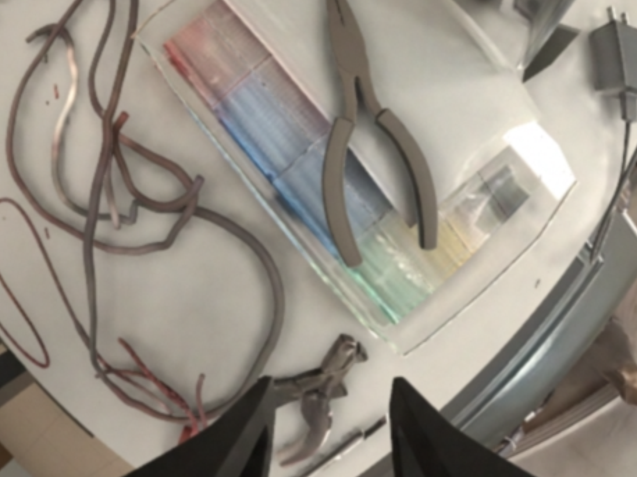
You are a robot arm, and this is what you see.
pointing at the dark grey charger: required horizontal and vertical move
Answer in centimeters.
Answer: 16.5 centimetres to the right, then 11.2 centimetres up.
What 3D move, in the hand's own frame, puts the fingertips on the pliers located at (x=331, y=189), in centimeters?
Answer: 0.1 centimetres to the left, then 4.7 centimetres up, then 5.9 centimetres forward.
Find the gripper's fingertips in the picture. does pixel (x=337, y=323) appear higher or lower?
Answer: Higher.
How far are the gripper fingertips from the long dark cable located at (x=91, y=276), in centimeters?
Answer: About 14.6 centimetres.
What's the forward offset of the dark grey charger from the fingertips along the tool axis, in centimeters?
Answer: About 9.2 centimetres.
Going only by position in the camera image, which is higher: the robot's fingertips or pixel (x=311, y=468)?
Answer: The robot's fingertips.
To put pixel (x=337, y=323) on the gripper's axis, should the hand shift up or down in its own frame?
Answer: Down.
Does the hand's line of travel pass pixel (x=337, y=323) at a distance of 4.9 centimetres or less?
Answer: Yes.
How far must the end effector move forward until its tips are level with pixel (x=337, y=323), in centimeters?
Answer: About 9.2 centimetres.
